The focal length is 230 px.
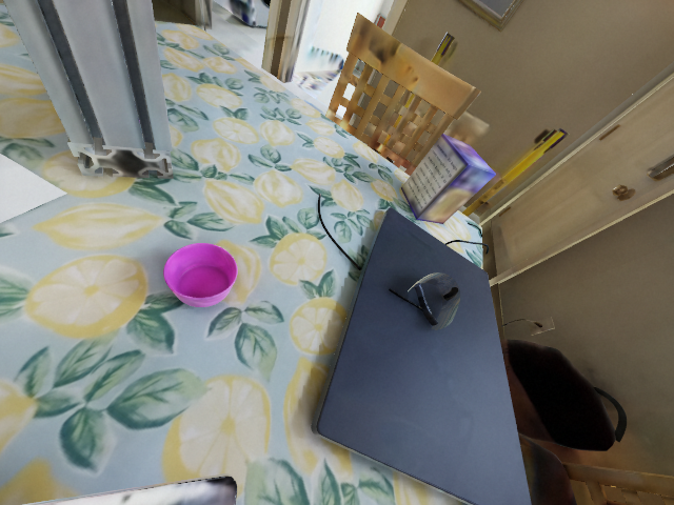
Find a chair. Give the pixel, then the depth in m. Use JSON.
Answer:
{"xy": [417, 68], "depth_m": 0.703}

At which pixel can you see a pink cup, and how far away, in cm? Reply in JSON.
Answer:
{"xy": [199, 264], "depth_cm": 23.8}

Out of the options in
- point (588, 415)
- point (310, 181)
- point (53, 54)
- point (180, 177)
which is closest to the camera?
point (53, 54)

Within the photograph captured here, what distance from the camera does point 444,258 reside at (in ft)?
1.308

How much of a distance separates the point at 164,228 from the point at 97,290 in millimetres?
81

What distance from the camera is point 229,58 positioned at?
0.558 meters

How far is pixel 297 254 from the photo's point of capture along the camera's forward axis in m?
0.301

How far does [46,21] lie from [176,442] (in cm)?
31.6

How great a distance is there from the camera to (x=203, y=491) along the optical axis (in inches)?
3.83

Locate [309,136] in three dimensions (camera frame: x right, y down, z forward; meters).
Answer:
(-0.060, -0.249, 0.493)

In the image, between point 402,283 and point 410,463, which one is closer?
point 410,463

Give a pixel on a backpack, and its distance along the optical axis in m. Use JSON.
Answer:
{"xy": [540, 375], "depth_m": 0.809}

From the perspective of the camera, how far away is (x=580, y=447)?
2.072 ft

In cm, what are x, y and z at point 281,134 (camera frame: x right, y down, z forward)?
(-10.9, -23.3, 45.4)

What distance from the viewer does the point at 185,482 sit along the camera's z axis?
0.319 feet

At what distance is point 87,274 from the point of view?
19.9 cm

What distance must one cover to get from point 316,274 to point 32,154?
1.058ft

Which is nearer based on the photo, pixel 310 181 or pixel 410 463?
pixel 410 463

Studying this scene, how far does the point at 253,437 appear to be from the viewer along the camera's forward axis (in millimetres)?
181

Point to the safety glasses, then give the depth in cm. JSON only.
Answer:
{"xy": [444, 316], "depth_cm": 30.2}

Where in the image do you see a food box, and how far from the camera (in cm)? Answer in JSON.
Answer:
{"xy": [462, 169], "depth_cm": 38.5}

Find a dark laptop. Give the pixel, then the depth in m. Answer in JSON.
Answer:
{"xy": [453, 394], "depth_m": 0.252}

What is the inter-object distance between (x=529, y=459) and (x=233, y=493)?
2.748ft
